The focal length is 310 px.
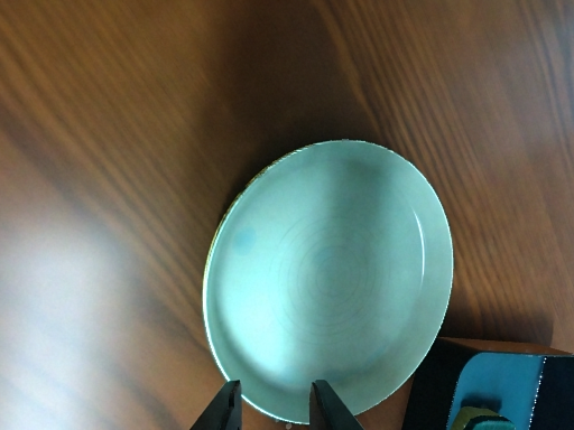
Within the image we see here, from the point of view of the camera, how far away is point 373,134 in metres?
0.233

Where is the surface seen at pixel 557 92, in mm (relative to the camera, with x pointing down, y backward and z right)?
(-123, -309, 271)

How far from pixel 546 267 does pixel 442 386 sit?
0.198 m

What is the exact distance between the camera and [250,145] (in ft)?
0.652

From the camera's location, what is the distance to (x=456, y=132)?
0.264 meters

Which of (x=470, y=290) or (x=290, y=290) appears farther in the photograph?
(x=470, y=290)

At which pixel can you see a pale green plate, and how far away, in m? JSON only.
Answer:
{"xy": [375, 306], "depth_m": 0.234}

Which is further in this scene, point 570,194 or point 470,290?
point 570,194

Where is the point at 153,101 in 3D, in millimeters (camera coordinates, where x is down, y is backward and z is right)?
(-65, -176, -76)

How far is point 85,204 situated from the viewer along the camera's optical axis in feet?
0.551

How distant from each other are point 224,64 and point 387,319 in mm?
214

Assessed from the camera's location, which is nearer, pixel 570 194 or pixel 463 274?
pixel 463 274

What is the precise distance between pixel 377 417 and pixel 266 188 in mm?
217

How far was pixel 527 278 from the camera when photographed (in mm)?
319

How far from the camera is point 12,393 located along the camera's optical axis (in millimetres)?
164

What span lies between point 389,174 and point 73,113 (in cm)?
19.8

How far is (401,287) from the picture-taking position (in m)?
0.242

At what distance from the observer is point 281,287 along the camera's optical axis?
0.666ft
